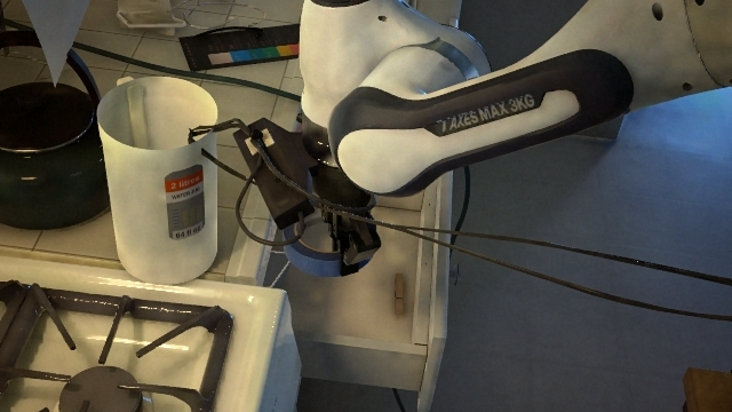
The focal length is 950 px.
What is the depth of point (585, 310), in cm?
239.4
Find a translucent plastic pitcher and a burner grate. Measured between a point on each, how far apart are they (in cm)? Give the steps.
Translucent plastic pitcher: pixel (148, 210), depth ≈ 100.5 cm
Burner grate: pixel (141, 310), depth ≈ 106.0 cm
Offset across the image ≈ 11.4 cm
Depth offset = 106.0 - 100.5 = 5.5 cm
Total distance = √(offset across the image² + depth offset²) = √(11.4² + 5.5²) = 12.7 cm
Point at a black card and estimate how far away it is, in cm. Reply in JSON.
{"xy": [230, 45], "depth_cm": 147.0}
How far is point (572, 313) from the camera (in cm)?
238.5
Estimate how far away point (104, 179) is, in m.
1.130
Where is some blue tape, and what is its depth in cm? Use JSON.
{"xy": [311, 263], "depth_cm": 106.6}
